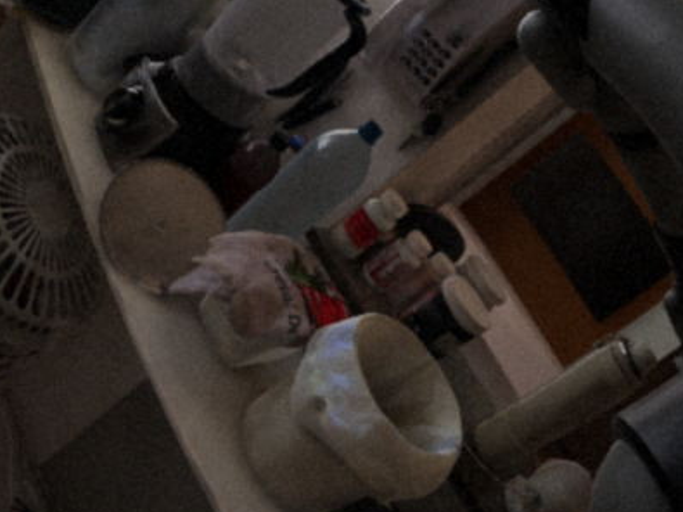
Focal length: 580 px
The telephone at (x=384, y=38) lies at roughly 74.6 centimetres from the camera.
Of the white bin at (x=338, y=443) and the beige thermos bottle at (x=602, y=383), the lower depth value goes to the white bin.
In this image, the depth of the point at (x=659, y=402) is roughly 19.4 centimetres.
The point at (x=469, y=78) lies at roughly 73.9 centimetres from the camera.
